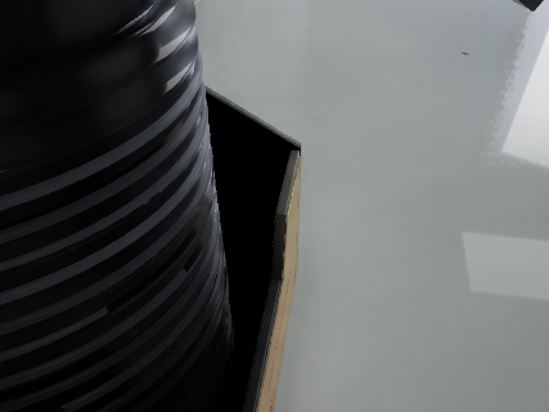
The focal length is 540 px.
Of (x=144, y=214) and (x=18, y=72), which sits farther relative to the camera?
(x=144, y=214)

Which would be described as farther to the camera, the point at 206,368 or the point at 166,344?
the point at 206,368

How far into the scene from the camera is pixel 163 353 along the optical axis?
10.6 centimetres

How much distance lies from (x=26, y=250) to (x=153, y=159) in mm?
23

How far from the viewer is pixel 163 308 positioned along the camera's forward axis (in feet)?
0.33

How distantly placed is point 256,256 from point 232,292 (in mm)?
16

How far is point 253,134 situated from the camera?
6.18 inches

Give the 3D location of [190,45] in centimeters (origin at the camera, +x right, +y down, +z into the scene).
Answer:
(-1.5, -2.8, 9.6)

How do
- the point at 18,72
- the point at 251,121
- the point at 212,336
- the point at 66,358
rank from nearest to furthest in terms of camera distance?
the point at 18,72, the point at 66,358, the point at 212,336, the point at 251,121

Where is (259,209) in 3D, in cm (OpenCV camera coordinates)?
(-0.5, 0.1, 17.4)

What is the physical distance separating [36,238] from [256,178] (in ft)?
0.31

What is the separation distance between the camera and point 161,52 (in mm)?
80

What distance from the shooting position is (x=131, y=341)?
0.316 ft

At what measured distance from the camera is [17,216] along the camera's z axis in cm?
7.3

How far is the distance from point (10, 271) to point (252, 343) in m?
0.10

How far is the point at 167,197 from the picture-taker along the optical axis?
0.10 meters

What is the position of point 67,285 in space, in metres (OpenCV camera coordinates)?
(-0.032, 0.012, 0.083)

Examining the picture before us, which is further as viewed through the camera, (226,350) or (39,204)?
(226,350)

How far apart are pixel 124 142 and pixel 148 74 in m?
0.01

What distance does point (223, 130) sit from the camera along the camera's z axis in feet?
0.52

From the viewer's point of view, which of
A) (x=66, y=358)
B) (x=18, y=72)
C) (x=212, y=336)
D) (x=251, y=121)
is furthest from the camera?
(x=251, y=121)

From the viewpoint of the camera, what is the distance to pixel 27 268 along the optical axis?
0.249 ft

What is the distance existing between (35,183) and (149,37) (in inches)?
1.03
